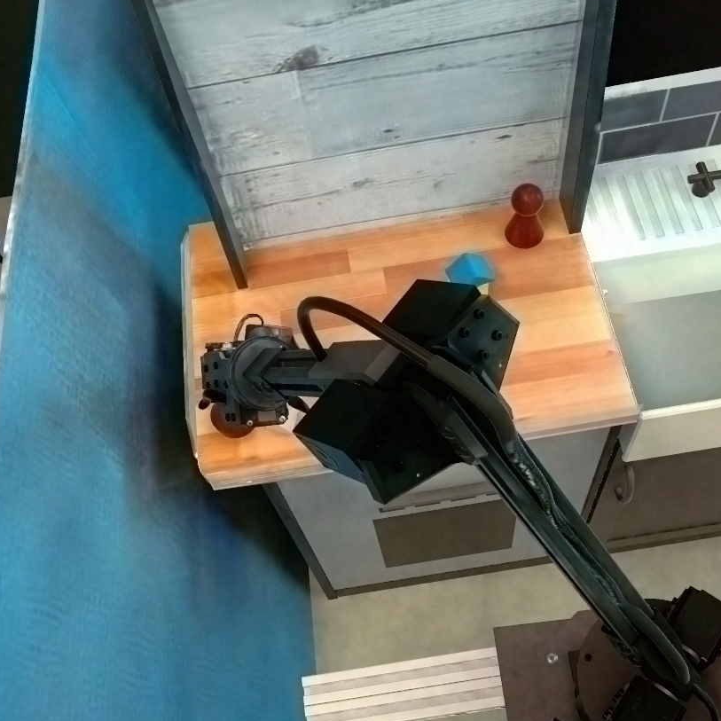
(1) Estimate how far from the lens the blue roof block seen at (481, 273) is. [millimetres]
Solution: 809
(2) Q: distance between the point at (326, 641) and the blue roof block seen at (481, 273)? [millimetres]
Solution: 668
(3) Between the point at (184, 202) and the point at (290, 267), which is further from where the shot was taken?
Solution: point at (184, 202)
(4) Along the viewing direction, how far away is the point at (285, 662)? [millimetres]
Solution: 1133
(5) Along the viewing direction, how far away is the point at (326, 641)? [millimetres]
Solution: 1260
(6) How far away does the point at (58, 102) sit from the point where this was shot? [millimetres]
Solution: 865
